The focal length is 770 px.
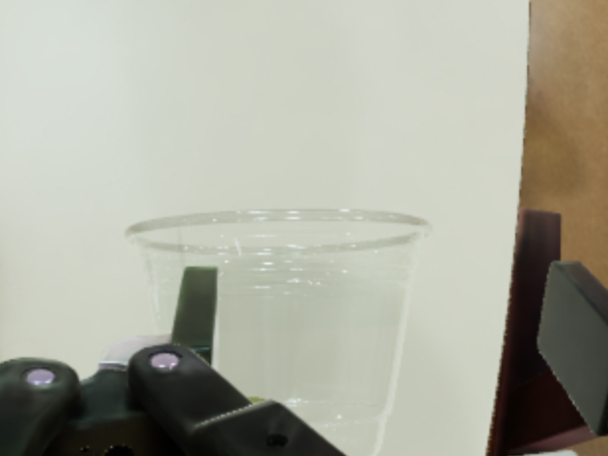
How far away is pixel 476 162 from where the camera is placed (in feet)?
1.03

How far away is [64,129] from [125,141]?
0.086 feet

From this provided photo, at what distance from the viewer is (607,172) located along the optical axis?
3.962 ft

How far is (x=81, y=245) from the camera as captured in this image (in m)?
0.28

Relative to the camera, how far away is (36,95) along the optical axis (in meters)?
0.31

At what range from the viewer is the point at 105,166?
0.30 m

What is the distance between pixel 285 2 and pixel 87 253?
0.14 m

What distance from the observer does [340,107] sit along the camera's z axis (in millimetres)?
318

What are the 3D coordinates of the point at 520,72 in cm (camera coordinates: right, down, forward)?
(9.8, -6.8, 33.5)

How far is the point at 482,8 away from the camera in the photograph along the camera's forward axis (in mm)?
346

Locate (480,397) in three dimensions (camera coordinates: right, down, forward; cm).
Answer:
(6.6, 6.4, 27.9)

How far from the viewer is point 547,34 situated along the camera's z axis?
1.30 meters

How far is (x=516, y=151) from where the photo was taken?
0.32 meters

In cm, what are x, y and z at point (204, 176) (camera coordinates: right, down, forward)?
(-3.9, -2.0, 30.0)

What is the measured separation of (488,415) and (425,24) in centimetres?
17.3

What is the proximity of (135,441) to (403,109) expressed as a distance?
234 mm
